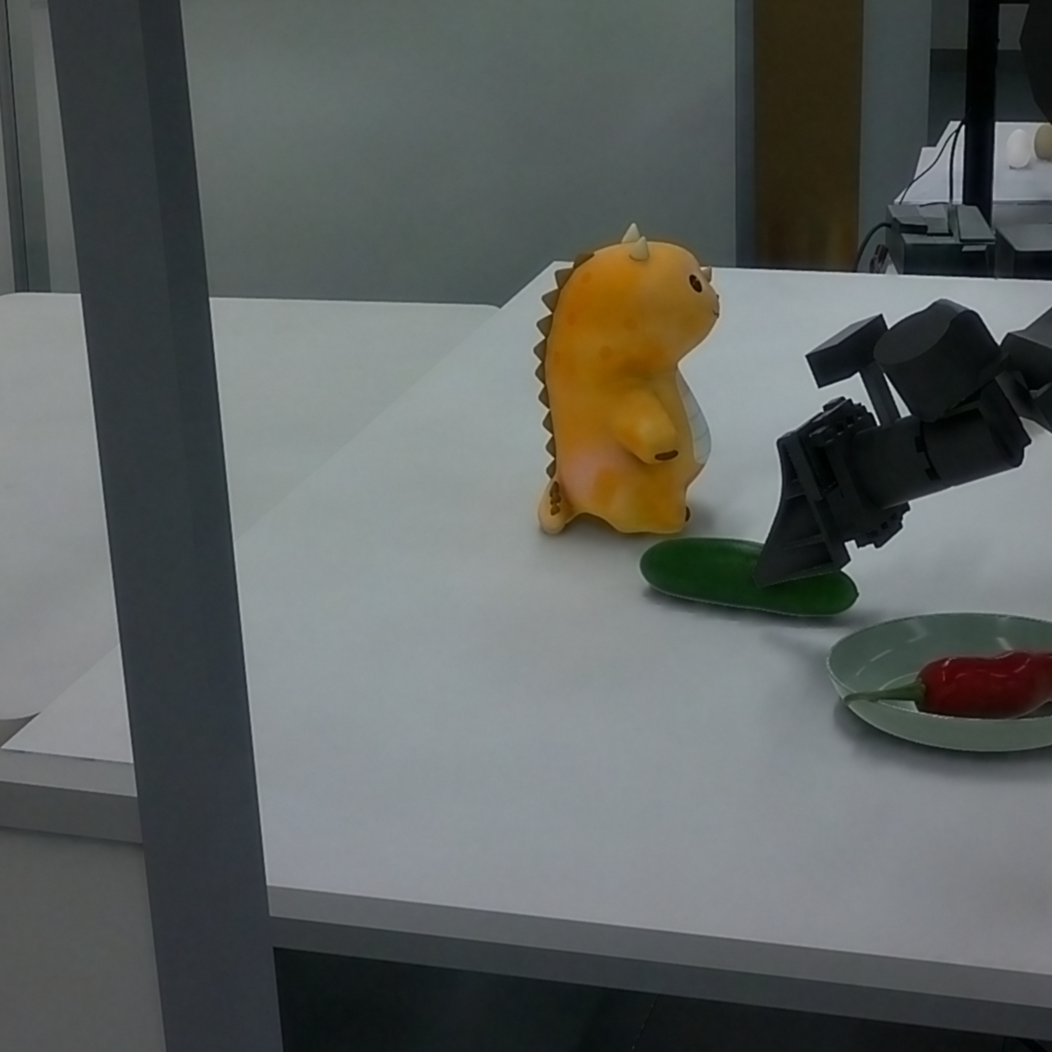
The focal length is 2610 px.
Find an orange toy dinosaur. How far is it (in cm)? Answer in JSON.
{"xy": [596, 371], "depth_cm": 204.7}
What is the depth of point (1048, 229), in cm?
302.4
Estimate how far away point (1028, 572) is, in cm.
197.1
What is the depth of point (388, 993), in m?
2.944
